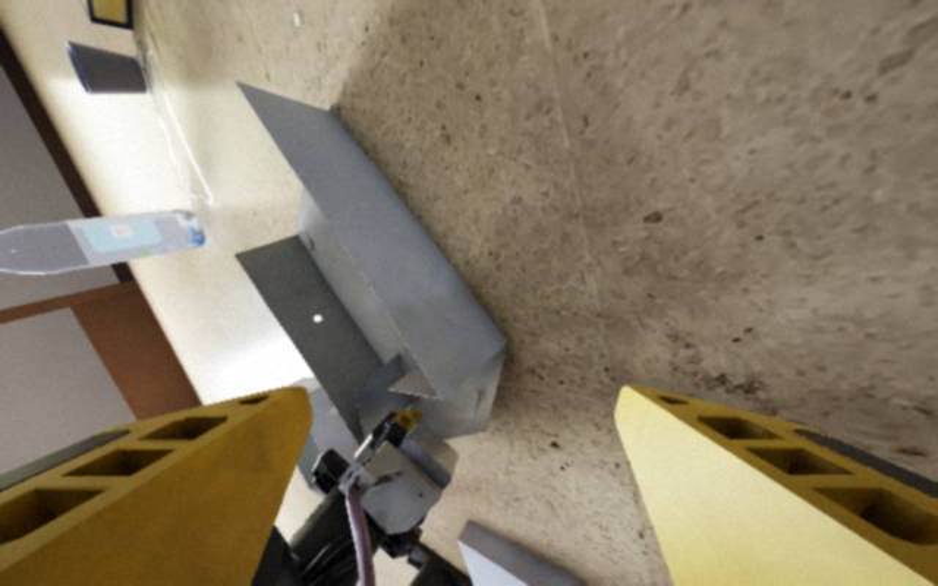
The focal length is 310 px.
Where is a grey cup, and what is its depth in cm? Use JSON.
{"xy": [100, 63], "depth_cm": 52.6}
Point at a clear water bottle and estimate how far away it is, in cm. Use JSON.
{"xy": [30, 252], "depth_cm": 53.0}
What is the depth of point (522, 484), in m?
0.316
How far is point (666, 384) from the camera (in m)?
0.193
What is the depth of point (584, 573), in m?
0.305
